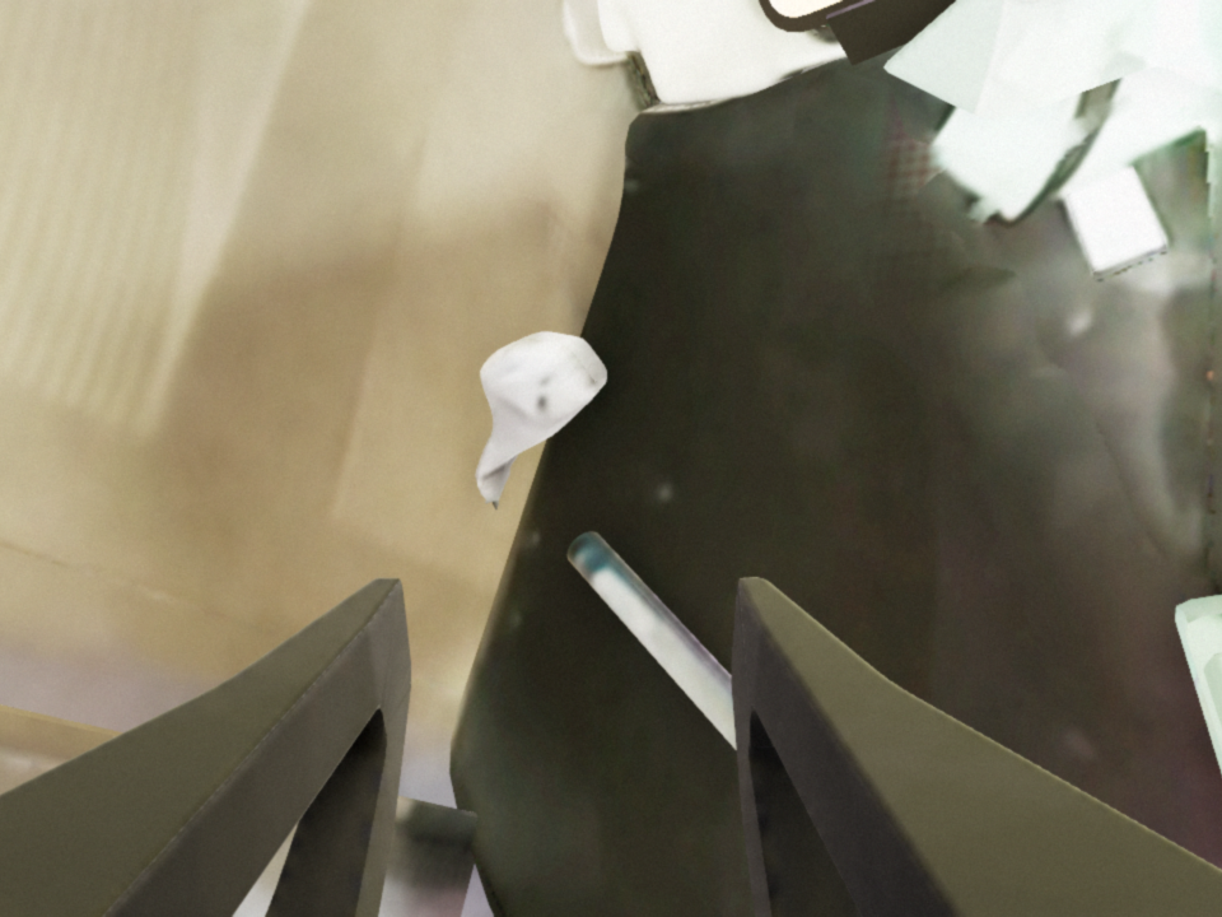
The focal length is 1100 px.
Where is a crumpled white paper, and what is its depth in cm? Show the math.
Pixel: (536, 380)
Endpoints: (480, 374), (551, 435)
Apparent size = √((551 - 480)² + (435 - 374)²) = 94 px
Actual size ≈ 2.3 cm
Distance = focal length × actual size / apparent size = 1100 × 2.3 / 94 = 26.9 cm
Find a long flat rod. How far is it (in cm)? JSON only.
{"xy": [619, 589], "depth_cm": 23.6}
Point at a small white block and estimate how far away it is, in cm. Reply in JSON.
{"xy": [1101, 208], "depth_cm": 21.6}
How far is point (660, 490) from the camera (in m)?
0.254
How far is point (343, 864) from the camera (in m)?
0.102
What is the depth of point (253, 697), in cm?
8.2
